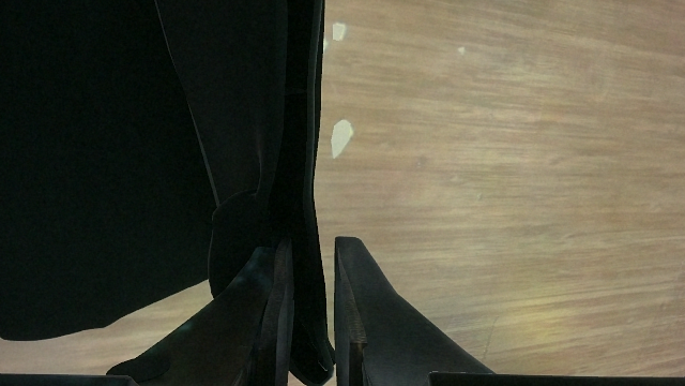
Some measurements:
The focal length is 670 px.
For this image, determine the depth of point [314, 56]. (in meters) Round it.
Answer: 0.12 meters
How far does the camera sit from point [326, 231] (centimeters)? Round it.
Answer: 30 centimeters
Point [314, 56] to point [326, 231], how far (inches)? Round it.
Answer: 7 inches
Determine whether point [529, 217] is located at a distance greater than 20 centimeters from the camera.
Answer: Yes
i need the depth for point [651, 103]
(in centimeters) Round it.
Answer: 39 centimeters
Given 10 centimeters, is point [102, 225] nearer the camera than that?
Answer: No
